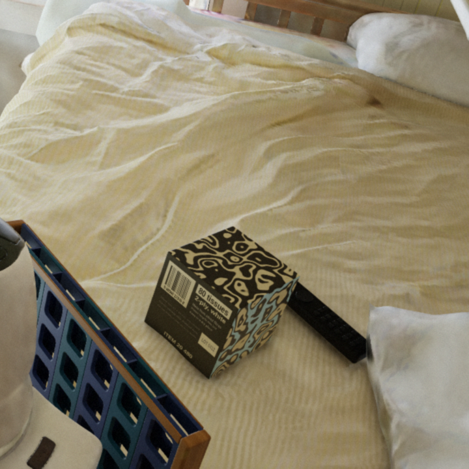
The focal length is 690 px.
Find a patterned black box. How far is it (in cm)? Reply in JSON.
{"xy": [205, 301], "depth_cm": 78.1}
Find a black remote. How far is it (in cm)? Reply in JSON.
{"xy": [352, 348], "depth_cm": 87.2}
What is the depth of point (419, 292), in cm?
103.5
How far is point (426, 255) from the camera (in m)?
1.10
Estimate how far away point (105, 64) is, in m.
1.47
